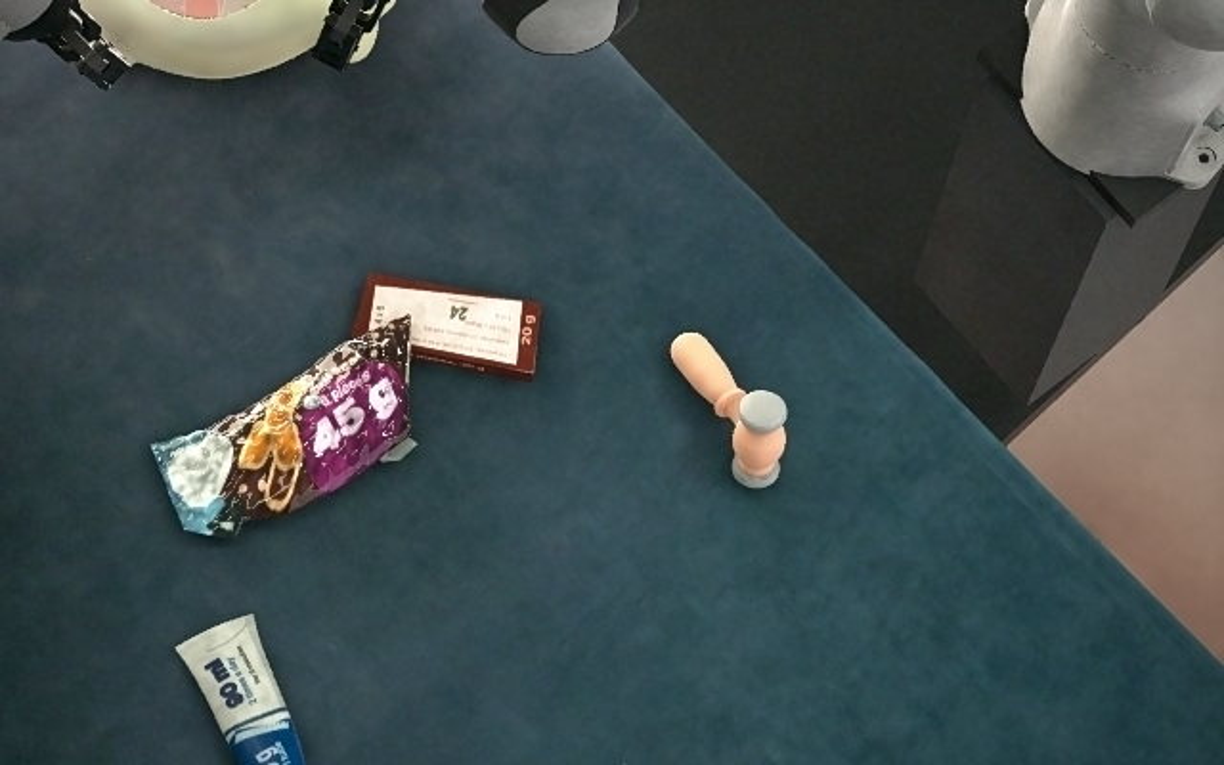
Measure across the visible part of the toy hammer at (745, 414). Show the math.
Real size: about 10.7 cm
Edge pixels: (706, 340), (778, 474)
Size in the image = sqrt((778 - 706)^2 + (474 - 340)^2) = 152 px
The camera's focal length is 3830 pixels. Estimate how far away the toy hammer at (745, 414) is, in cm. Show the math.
Depth = focal length * real size / size in the image = 3830 * 10.7 / 152 = 269.6 cm
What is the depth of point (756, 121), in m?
3.38
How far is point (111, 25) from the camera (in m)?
2.71
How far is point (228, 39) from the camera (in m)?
2.70
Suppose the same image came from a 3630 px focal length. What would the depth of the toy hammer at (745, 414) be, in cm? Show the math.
Depth = focal length * real size / size in the image = 3630 * 10.7 / 152 = 255.5 cm
